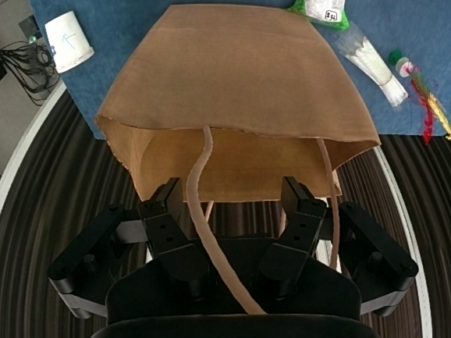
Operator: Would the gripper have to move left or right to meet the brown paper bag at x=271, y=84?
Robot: right
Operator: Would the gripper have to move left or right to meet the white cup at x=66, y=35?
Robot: left
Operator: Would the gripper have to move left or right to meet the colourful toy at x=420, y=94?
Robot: right
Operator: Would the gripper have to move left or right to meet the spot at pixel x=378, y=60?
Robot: right
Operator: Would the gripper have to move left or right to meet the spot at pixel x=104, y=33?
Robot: left
